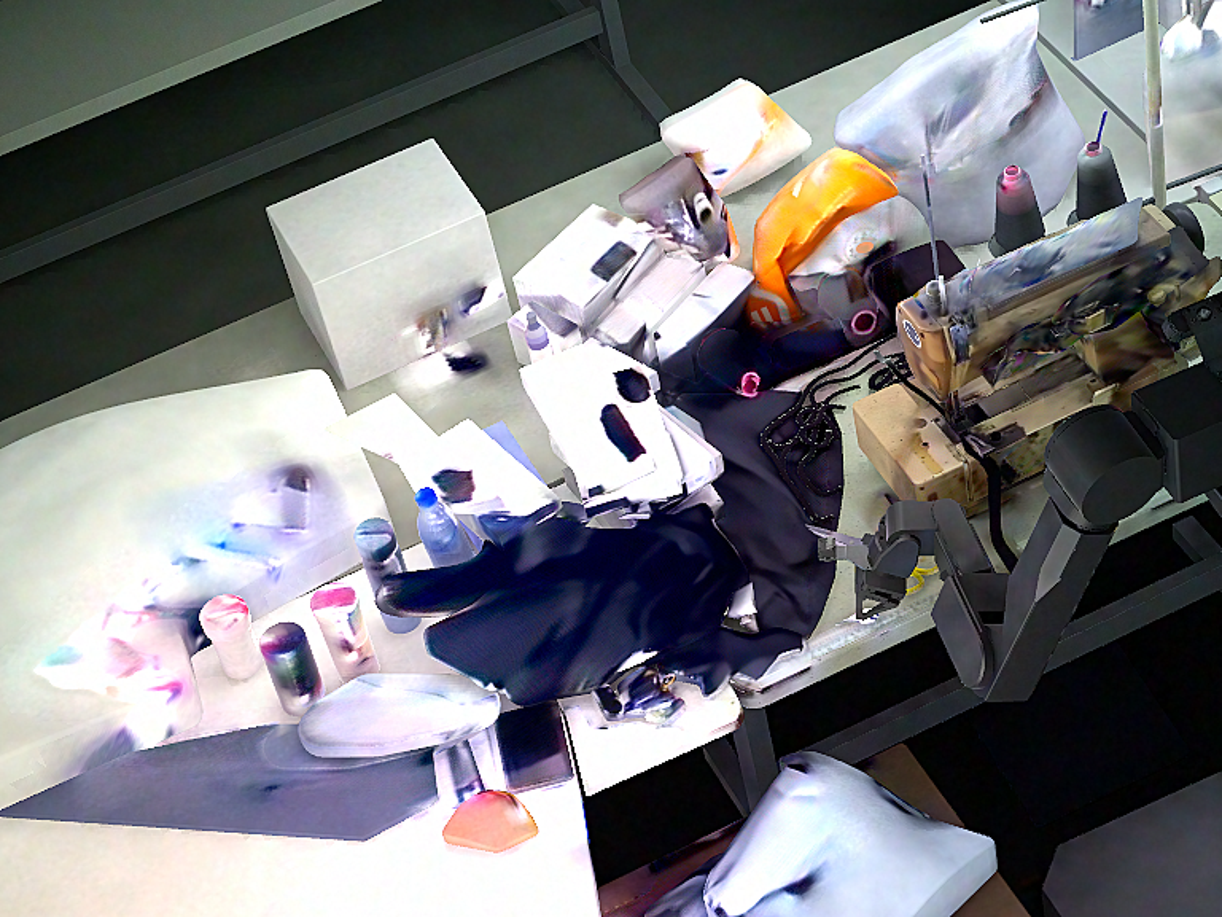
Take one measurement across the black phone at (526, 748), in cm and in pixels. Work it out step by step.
Real size: about 9.9 cm
Endpoints: (499, 754), (566, 740)
Size in the image = sqrt((566 - 499)^2 + (754 - 740)^2) = 68 px
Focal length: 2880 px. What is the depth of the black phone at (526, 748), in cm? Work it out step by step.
Depth = focal length * real size / size in the image = 2880 * 9.9 / 68 = 419.3 cm
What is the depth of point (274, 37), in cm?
561.1
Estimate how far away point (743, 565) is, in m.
4.330
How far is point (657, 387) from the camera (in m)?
4.644
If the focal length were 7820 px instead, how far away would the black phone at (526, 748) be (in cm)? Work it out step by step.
Depth = focal length * real size / size in the image = 7820 * 9.9 / 68 = 1138.5 cm
